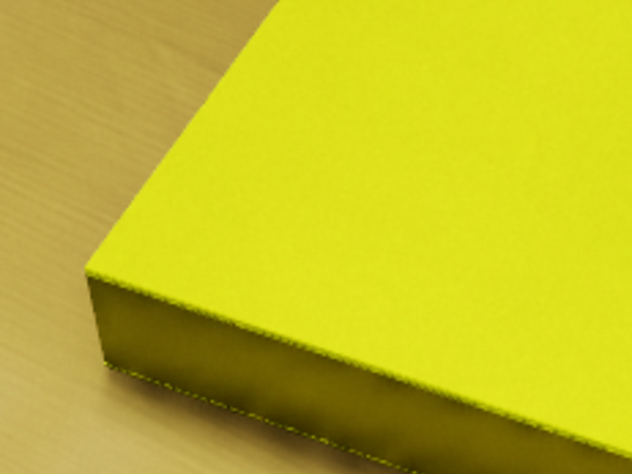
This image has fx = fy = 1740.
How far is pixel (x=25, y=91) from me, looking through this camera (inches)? Around 21.5 in.
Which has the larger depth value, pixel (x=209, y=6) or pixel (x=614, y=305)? Pixel (x=209, y=6).
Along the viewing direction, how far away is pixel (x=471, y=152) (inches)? Around 18.3 in.
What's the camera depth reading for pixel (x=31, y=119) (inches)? Around 21.2 in.
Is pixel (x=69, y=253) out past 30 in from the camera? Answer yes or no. No.
